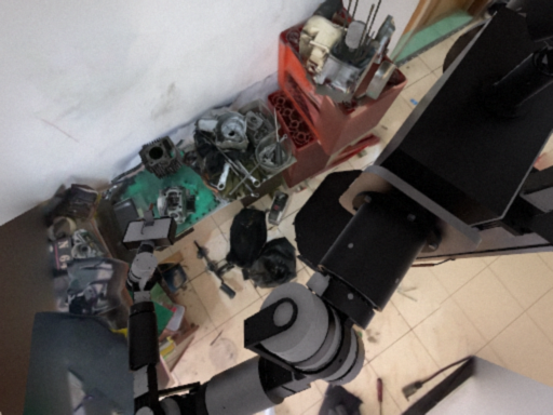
A string stretched from the black plastic bag at (269, 266) to the silver engine side cover at (219, 129) would measure 75.0 centimeters.
The distance from the camera to the silver engine side cover at (219, 129) comes out to 101.0 centimeters.
Measured from the camera, pixel (284, 251) is 142.7 centimeters away.
Between the black plastic bag at (269, 266) and the dark finned cylinder block at (158, 165), the more distant from the lens is the black plastic bag.
The distance from the camera to pixel (201, 178) comes out to 105.9 centimeters.
The camera is separated from pixel (103, 325) by 78.5 centimeters.
